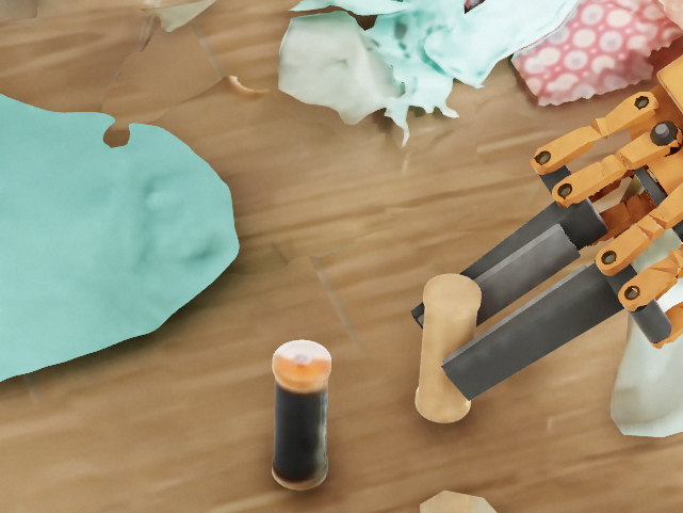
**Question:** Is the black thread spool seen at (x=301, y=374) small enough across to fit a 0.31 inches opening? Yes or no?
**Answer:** No.

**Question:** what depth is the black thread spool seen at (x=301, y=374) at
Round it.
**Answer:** 34 inches.

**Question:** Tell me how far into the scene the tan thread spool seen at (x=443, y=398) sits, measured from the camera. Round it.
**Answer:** 36 inches.

